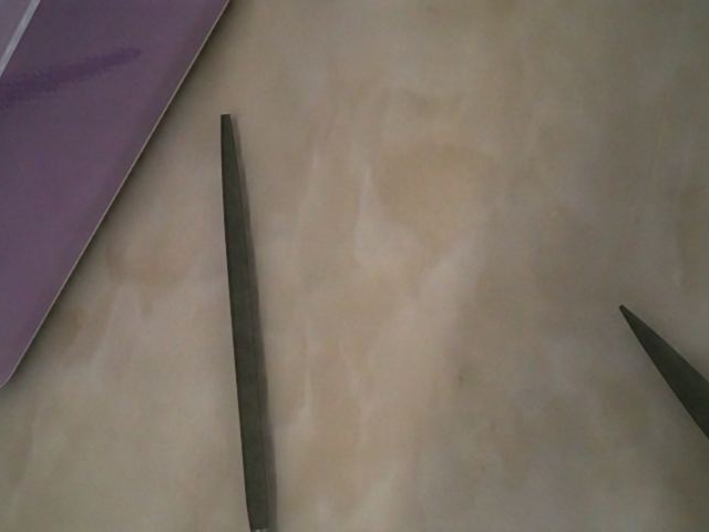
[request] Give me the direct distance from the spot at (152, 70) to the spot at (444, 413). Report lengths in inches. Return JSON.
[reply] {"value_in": 3.8}
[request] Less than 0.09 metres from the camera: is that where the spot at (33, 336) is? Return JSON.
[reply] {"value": false}
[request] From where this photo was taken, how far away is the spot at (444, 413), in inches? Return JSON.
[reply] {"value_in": 7.4}
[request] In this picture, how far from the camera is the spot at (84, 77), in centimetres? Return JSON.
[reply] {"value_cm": 17.4}
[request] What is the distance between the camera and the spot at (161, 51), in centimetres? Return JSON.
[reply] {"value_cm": 19.0}
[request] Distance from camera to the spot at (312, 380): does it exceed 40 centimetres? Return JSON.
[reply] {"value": false}
